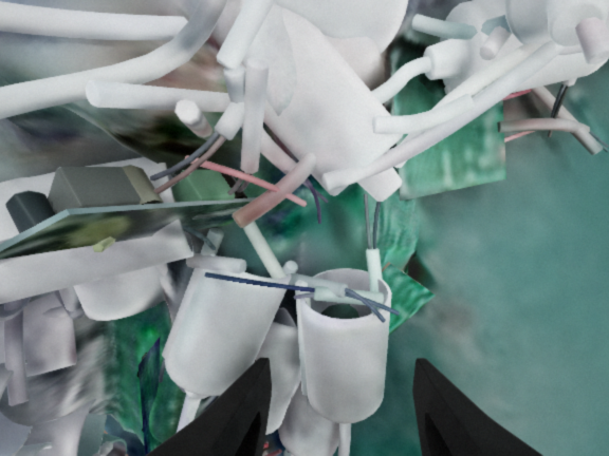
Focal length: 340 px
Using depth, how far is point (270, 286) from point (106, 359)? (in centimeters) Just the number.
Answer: 8.7
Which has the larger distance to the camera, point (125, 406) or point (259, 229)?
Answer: point (125, 406)
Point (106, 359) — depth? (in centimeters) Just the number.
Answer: 13.7
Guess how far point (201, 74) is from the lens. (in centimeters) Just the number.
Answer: 8.9
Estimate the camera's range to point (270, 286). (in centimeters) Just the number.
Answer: 9.1
